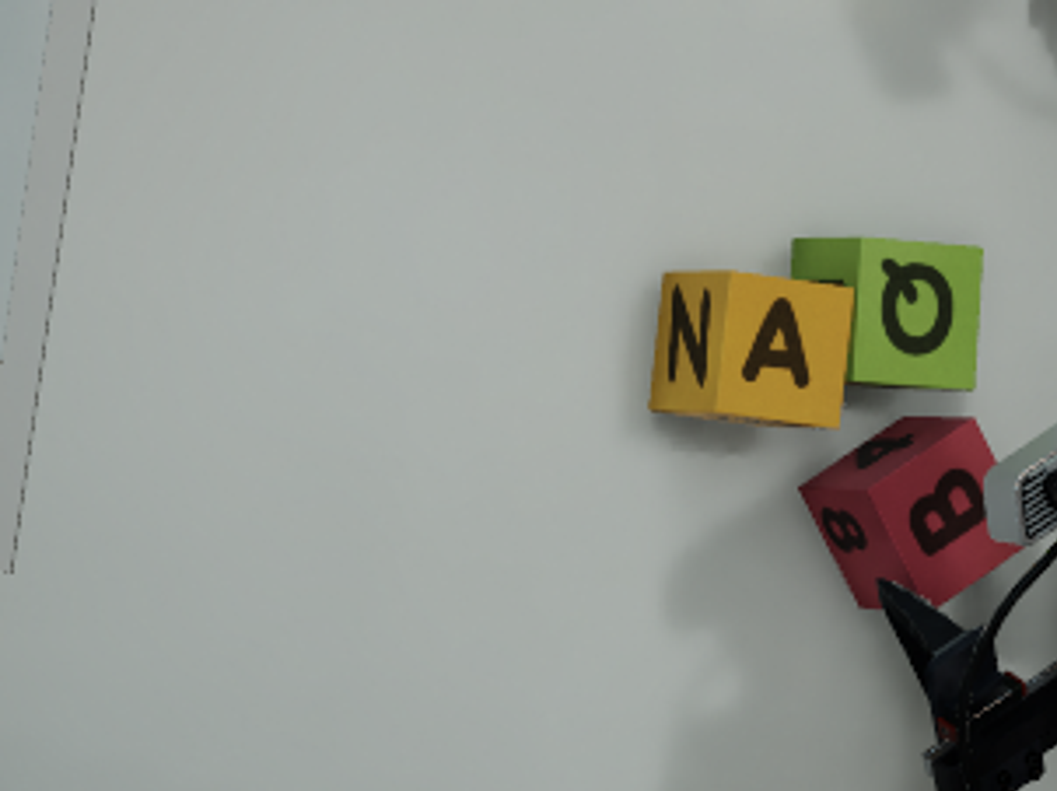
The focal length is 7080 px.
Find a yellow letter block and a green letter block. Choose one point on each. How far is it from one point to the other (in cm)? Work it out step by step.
Yellow letter block: at (775, 341), depth: about 242.9 cm
Green letter block: at (890, 320), depth: about 245.2 cm
Gap in the image plane: about 4.0 cm
Depth gap = 245.2 - 242.9 = 2.3 cm
Distance = sqrt(gap in the image plane^2 + depth gap^2) = sqrt(4.0^2 + 2.3^2) = 4.6 cm
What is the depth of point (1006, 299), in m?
2.532
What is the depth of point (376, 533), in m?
2.412
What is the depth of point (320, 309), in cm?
240.0
